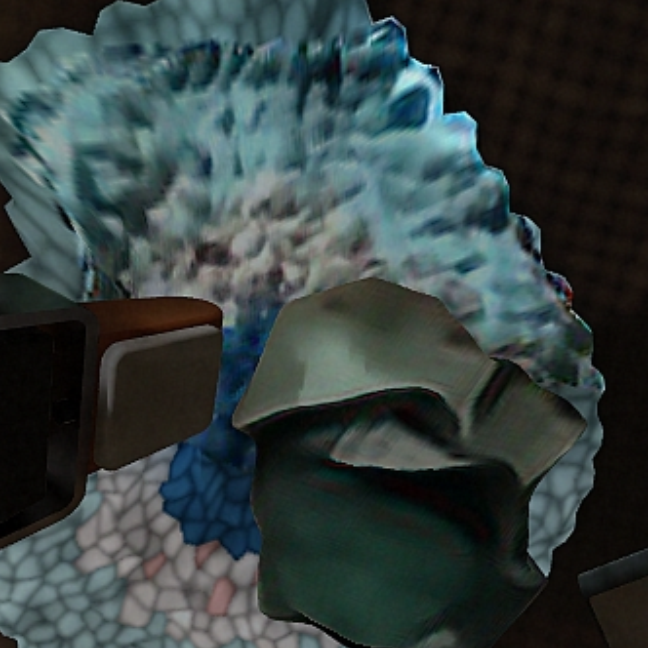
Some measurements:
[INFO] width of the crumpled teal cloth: 8.3 centimetres.
